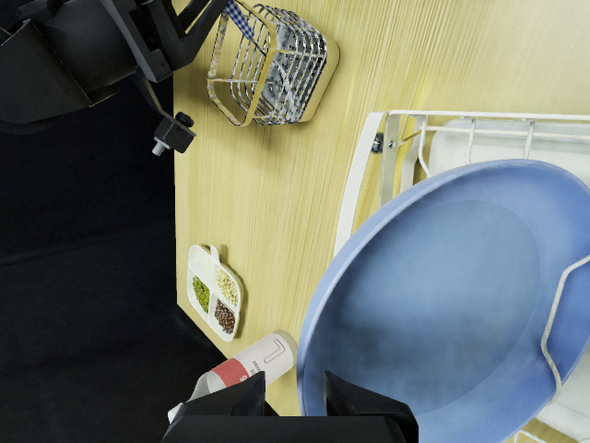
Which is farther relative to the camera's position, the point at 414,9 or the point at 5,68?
the point at 414,9

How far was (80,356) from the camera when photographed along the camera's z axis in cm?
77.1

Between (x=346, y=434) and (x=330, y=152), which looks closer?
(x=346, y=434)

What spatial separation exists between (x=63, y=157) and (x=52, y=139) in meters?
0.059

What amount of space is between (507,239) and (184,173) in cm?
57.9

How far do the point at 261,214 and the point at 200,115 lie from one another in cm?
20.6

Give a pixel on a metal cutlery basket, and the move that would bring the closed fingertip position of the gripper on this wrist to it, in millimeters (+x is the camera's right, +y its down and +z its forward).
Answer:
(318, 53), offset (23, -250, 153)

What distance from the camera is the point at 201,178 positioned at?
629 millimetres

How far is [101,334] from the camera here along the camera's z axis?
32.69 inches

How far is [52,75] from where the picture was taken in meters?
0.225

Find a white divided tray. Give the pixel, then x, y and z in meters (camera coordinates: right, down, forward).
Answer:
(209,261), at (-0.168, 0.079, 0.677)

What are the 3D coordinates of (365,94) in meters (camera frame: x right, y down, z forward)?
(0.073, -0.132, 0.358)

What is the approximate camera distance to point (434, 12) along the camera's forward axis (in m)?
0.294

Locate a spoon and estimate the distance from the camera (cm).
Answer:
[242,23], 31.6 cm

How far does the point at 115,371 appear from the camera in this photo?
0.752 meters

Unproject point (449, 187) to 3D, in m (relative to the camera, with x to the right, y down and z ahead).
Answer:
(0.085, -0.019, 0.190)

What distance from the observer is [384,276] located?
19.8 centimetres

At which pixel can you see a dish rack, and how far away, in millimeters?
(380, 145), 266 millimeters

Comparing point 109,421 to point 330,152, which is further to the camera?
point 109,421

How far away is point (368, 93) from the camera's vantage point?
355 millimetres

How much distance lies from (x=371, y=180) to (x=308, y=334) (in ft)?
0.818
